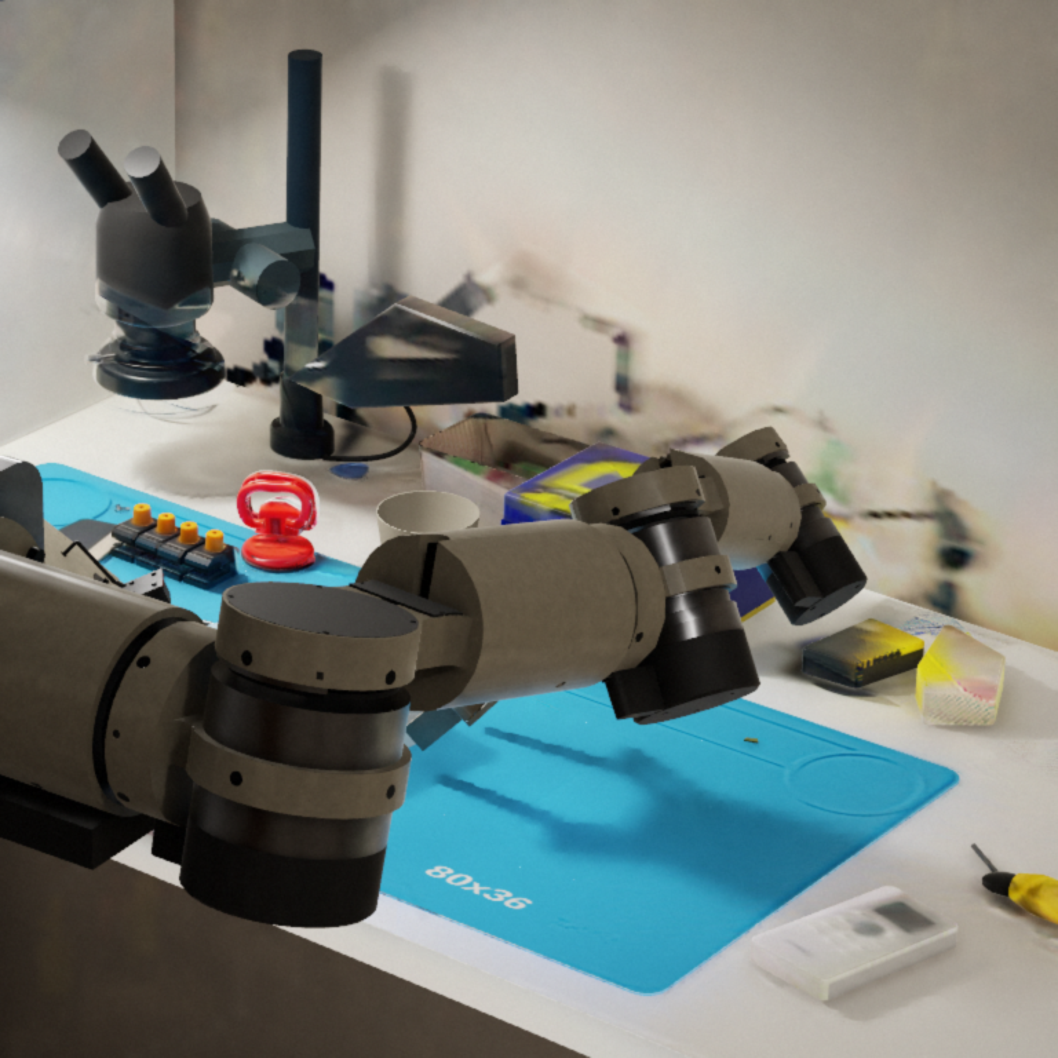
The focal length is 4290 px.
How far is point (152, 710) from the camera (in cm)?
228.6
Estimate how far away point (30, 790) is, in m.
2.38
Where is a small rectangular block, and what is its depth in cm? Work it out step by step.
Position in the image: (863, 656)
Opposite edges: (804, 673), (913, 636)
Apparent size = sqrt((913 - 804)^2 + (673 - 636)^2) = 115 px
Physical size: about 8.4 cm
Distance from the camera = focal length * physical size / apparent size = 4290 * 8.4 / 115 = 313.4 cm
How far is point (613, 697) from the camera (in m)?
2.45
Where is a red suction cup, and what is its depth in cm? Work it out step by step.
Position in the image: (272, 522)
Opposite edges: (278, 471), (278, 574)
Apparent size = 574 - 471 = 103 px
Physical size: about 7.7 cm
Distance from the camera = focal length * physical size / apparent size = 4290 * 7.7 / 103 = 320.7 cm
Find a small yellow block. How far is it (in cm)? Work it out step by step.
Position in the image: (967, 679)
Opposite edges: (917, 672), (1003, 679)
Apparent size = sqrt((1003 - 917)^2 + (679 - 672)^2) = 86 px
Physical size: about 6.1 cm
Distance from the camera = focal length * physical size / apparent size = 4290 * 6.1 / 86 = 304.3 cm
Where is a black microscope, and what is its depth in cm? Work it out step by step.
Position in the image: (157, 232)
Opposite edges: (95, 261), (319, 254)
Apparent size = sqrt((319 - 95)^2 + (261 - 254)^2) = 224 px
Physical size: about 17.7 cm
Distance from the camera = focal length * physical size / apparent size = 4290 * 17.7 / 224 = 339.0 cm
